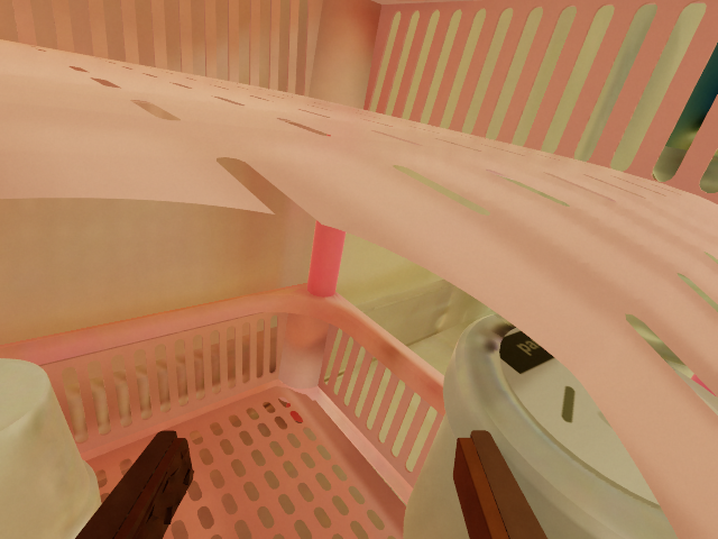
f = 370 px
* **camera depth of the pink basket rack at (578, 290):** 0.022 meters.
* **farther from lens, the spot at (364, 486) or the spot at (423, 101):** The spot at (364, 486).
* **farther from lens, the spot at (424, 367) or the spot at (88, 524):** The spot at (424, 367).
